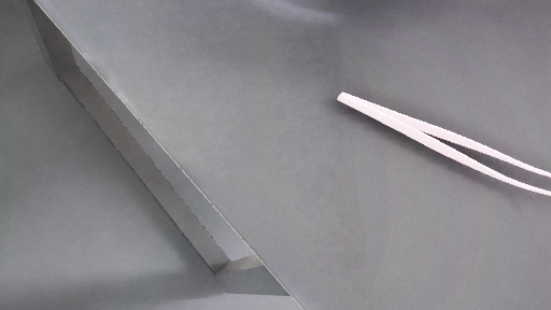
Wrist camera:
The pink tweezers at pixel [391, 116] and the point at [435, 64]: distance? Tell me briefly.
approx 3.9 cm
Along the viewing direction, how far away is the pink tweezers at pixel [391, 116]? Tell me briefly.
26.9 cm, roughly.
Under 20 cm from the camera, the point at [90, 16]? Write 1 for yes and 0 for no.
0
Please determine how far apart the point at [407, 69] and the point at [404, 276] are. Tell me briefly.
~9.4 cm
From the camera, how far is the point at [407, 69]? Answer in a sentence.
The depth is 28.2 cm.
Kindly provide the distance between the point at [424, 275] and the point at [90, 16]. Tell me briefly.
Looks like 17.9 cm.
